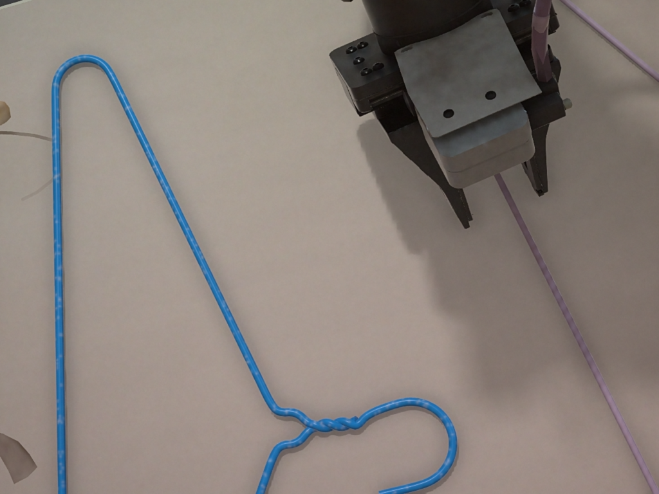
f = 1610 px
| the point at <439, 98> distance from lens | 0.71 metres |
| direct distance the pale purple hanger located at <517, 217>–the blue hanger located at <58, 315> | 0.24 metres |
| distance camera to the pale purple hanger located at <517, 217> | 0.81 metres |
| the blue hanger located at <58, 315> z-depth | 0.83 metres |
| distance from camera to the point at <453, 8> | 0.74 metres |
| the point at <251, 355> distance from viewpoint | 0.81 metres |
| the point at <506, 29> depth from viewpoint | 0.73 metres |
